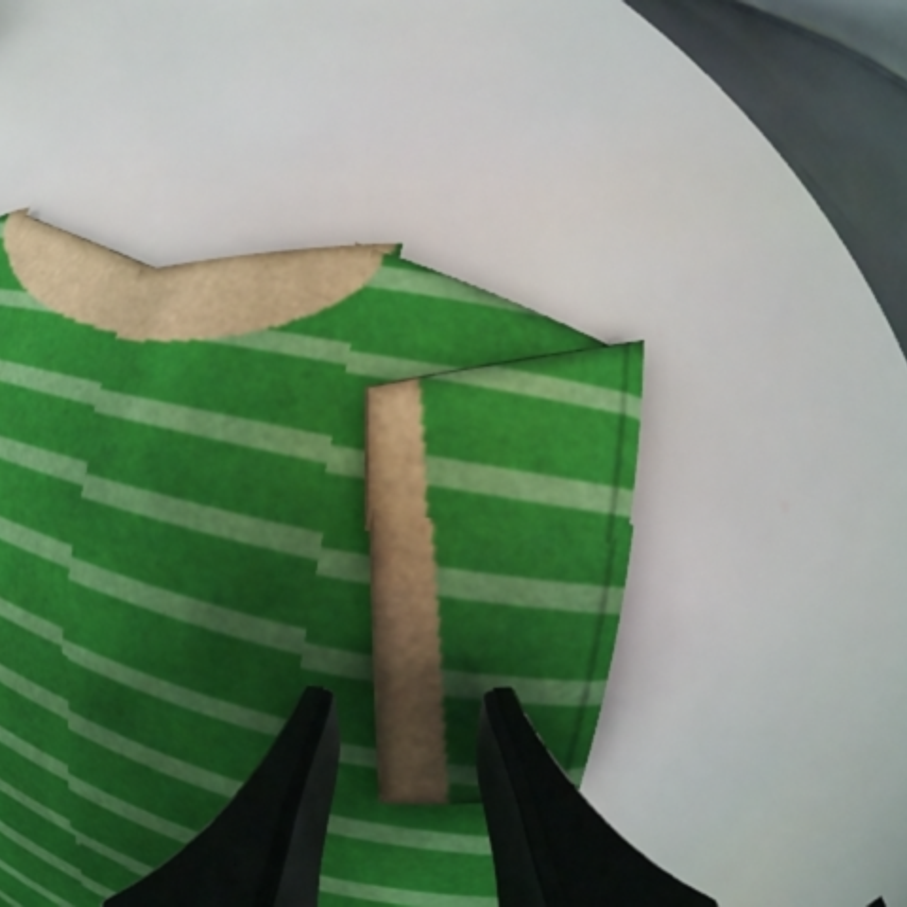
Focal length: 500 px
Operator: I need to point straight at the surface at (x=108, y=418). How much left/right, how much up/down?
Options: left by 3.5 inches, down by 2.2 inches | right by 3.5 inches, up by 2.2 inches | right by 3.5 inches, down by 2.2 inches | left by 3.5 inches, up by 2.2 inches
Robot: left by 3.5 inches, up by 2.2 inches
Operator: how much to nudge the hand left or right for the surface at (x=637, y=418)
Options: right by 2.5 inches | left by 2.5 inches
Robot: right by 2.5 inches
Operator: If the hand keeps moving straight where it points, how far until the fingertips are level with the surface at (x=637, y=418)?
Options: 1.8 inches | 2.8 inches
Robot: 1.8 inches
Operator: Relative to my fingertips, how far to the side is the surface at (x=658, y=647)?
Options: right by 2.9 inches | left by 2.9 inches
Robot: right by 2.9 inches
Operator: Still short of the surface at (x=658, y=647) after the jaws advance 0.4 inches straight ahead?
Options: No | Yes
Robot: Yes
